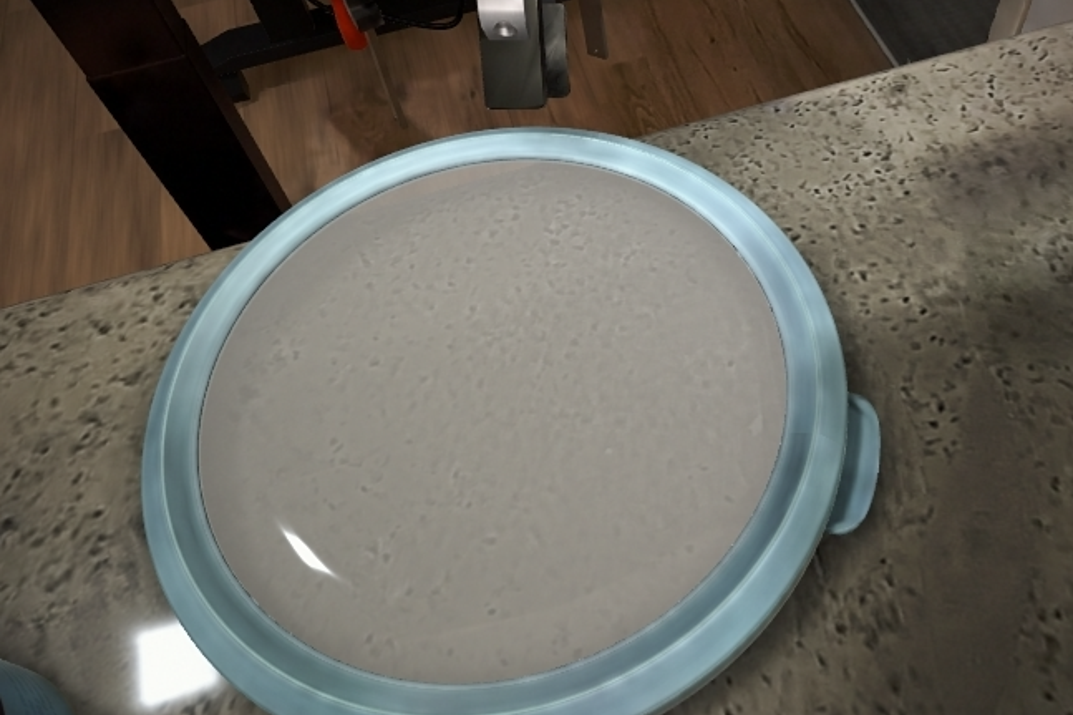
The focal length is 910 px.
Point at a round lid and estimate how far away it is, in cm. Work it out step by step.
Pixel: (329, 445)
Edges: (145, 427), (878, 427)
Apparent span = 878 − 145 = 733 px
True span ≈ 22.5 cm
Distance = focal length × true span ÷ apparent span = 910 × 22.5 ÷ 733 = 27.9 cm
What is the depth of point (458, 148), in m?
0.336
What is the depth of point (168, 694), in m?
0.252
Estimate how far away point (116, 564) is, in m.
0.274
